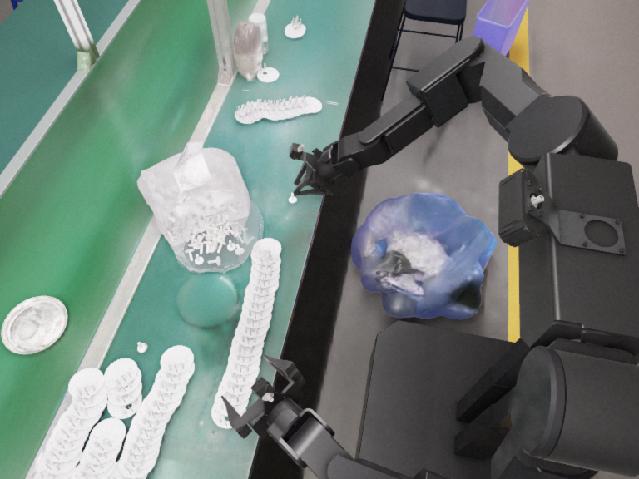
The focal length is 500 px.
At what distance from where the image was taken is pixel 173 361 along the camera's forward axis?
3.307ft

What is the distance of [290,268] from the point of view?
113.9 centimetres

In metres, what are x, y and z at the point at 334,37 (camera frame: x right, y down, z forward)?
(0.050, -0.651, 1.605)

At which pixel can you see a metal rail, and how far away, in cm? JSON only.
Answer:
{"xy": [124, 298], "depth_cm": 109.0}

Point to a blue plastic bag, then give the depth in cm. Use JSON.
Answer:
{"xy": [434, 271], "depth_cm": 178.3}

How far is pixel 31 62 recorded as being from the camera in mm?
1519

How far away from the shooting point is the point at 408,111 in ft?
3.387

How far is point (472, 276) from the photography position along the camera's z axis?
5.840 ft

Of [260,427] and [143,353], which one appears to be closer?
[260,427]

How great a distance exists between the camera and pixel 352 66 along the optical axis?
1.527 metres

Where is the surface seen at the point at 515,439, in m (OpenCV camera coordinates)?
(0.230, 0.235, 0.584)

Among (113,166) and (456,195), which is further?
(456,195)

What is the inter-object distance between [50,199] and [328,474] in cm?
95.7

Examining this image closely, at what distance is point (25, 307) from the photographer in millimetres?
1080

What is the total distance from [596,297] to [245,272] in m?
0.746

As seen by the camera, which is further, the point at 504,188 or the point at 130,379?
the point at 130,379

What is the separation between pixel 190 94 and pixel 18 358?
32.84 inches

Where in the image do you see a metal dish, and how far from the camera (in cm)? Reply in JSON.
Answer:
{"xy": [46, 318], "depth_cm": 106.5}

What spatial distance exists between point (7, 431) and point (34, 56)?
1141 millimetres

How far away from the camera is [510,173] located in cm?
227.8
